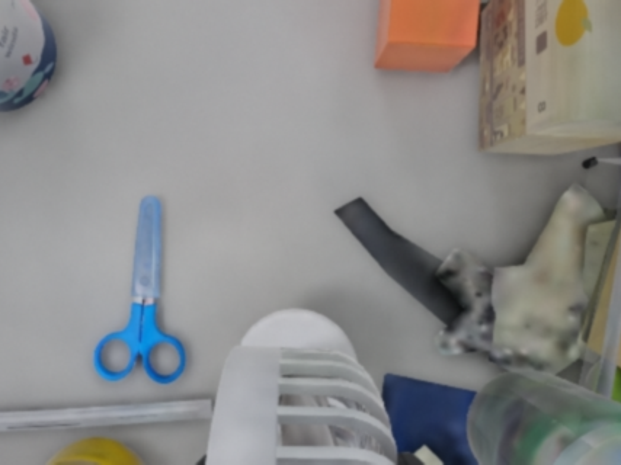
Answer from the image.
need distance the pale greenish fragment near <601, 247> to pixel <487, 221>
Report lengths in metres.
Estimated: 0.07m.
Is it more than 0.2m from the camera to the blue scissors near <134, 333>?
Yes
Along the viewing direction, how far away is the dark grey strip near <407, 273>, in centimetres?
Maybe 32cm.
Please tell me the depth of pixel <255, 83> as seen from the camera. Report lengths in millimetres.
About 322mm from the camera.
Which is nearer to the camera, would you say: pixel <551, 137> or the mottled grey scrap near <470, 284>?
Pixel <551, 137>, by the look of it.
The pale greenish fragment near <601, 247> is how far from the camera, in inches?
Looks like 11in.
